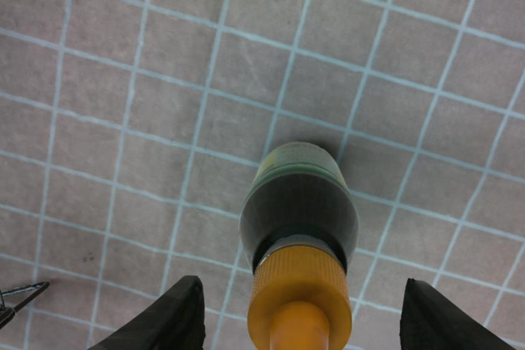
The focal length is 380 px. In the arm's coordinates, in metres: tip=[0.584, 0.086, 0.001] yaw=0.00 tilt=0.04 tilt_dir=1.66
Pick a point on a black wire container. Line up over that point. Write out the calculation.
Black wire container: pixel (0, 315)
Where the gripper would land: (302, 287)
Offset right in the image ≈ -0.184 m
Offset up in the image ≈ -0.076 m
Image right, in the arm's axes = (cos(yaw), sin(yaw)) = (cos(0.00), sin(0.00)) = (1.000, 0.000)
Image up, in the arm's axes = (-sin(yaw), cos(yaw)) = (0.000, 1.000)
Move = offset right × image right + offset up × image up = -0.184 × (1.000, 0.000) + (-0.076) × (0.000, 1.000) = (-0.184, -0.076) m
New position = tip + move = (0.584, 0.086) + (-0.184, -0.076) = (0.400, 0.010) m
Distance to move = √((-0.184)² + (-0.076)²) = 0.199 m
Lined up already (within 0.02 m)? 0.199 ≥ 0.02, so no
